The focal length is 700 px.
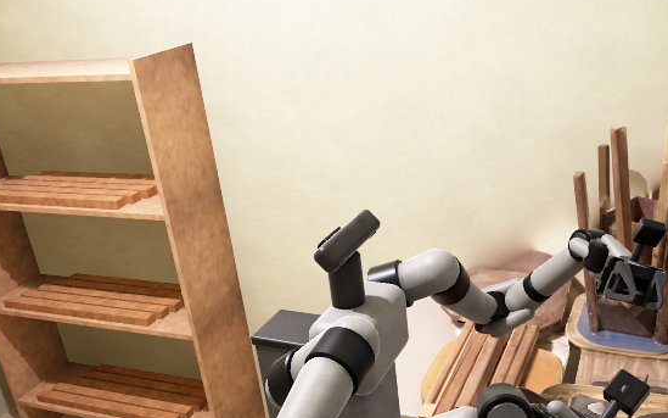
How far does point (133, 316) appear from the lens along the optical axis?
2566mm

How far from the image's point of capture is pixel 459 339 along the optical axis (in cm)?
187.2

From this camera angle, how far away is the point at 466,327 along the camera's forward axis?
1.924 meters

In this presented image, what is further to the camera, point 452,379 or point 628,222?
point 452,379

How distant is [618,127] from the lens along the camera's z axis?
4.782ft

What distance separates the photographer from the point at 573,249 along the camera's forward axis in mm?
1300

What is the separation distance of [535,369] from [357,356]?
919 mm

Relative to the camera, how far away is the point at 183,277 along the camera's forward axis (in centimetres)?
235.5

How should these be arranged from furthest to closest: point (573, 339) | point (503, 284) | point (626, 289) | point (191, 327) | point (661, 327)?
point (191, 327) → point (573, 339) → point (661, 327) → point (503, 284) → point (626, 289)

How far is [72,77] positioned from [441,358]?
4.602ft

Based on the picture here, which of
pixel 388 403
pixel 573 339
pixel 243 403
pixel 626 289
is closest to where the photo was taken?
pixel 626 289

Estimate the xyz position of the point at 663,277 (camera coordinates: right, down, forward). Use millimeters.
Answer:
(545, 112, 1123)

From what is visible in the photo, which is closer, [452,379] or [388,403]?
[388,403]

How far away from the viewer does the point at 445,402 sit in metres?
1.629

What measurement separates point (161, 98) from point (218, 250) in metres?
0.592

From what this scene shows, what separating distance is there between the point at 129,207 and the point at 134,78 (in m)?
0.474

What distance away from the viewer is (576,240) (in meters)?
1.300

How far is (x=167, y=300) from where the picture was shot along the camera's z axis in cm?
265.2

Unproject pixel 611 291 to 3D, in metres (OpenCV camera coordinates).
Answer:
(0.463, 0.138, 1.141)

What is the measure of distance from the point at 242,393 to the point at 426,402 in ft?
4.085

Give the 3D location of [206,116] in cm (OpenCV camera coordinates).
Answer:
(-43.4, -31.4, 243.7)

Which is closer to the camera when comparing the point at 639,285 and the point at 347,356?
the point at 347,356

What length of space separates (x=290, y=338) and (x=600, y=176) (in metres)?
1.050
